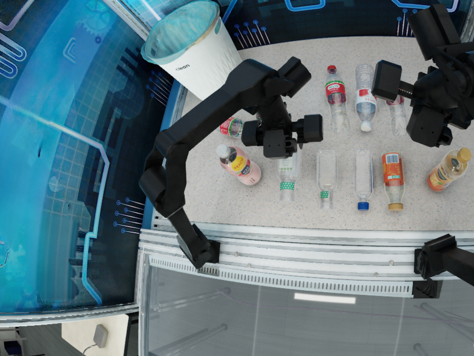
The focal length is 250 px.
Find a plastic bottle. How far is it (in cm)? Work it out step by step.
Position in the image: (242, 162)
Endpoints: (233, 175), (249, 156)
Span in the image = √((249 - 233)² + (175 - 156)²) = 25 px
Physical span ≈ 6.5 cm
Depth = focal length · physical span / span in the image = 250 · 6.5 / 25 = 65.0 cm
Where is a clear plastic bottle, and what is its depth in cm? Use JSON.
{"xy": [365, 75], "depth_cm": 63.3}
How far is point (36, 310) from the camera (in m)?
0.443
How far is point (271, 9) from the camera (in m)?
0.694
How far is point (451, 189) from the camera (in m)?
0.548
